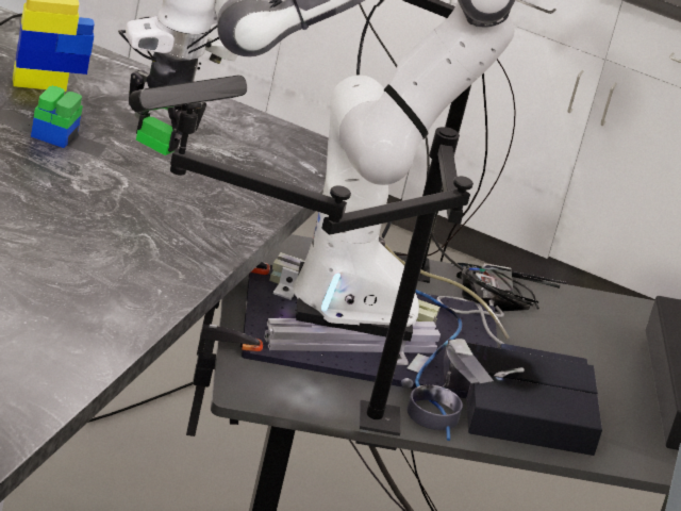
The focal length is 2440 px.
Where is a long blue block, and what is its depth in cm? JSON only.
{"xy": [27, 61], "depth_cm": 433.4}
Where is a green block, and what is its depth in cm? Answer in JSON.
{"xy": [151, 128], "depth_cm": 406.9}
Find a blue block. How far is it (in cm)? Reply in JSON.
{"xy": [42, 132], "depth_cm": 420.0}
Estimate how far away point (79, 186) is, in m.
4.10
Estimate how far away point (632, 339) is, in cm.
449.6
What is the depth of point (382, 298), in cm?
422.3
